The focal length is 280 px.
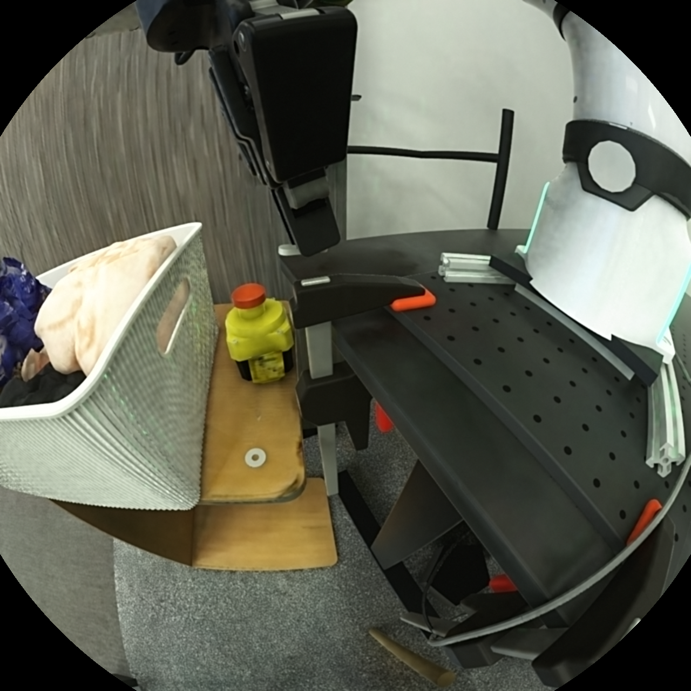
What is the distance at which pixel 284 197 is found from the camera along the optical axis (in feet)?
0.348

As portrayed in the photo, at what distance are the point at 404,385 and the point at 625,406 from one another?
16.2 cm

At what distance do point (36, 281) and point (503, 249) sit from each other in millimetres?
630

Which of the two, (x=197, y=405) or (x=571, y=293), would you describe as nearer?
(x=571, y=293)

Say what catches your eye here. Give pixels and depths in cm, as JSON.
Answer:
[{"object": "white basket", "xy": [58, 452], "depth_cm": 9.2}, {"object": "emergency stop button", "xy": [250, 338], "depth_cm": 26.1}]

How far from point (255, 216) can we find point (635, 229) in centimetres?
59.8

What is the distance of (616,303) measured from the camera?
12.0cm

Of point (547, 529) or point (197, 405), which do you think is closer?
point (547, 529)

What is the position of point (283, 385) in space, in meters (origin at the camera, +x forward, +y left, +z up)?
(0.291, 0.066, -0.043)

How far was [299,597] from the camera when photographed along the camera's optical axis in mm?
554

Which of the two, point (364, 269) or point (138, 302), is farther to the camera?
point (364, 269)

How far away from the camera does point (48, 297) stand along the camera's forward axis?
0.495 feet

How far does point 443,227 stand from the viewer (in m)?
0.811

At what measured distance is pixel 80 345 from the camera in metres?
0.165

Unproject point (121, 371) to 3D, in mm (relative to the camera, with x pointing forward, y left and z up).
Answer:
(113, 118, -13)

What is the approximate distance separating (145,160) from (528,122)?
117.8cm

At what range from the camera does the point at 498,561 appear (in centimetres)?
8.7

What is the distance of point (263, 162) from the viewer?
0.088 m
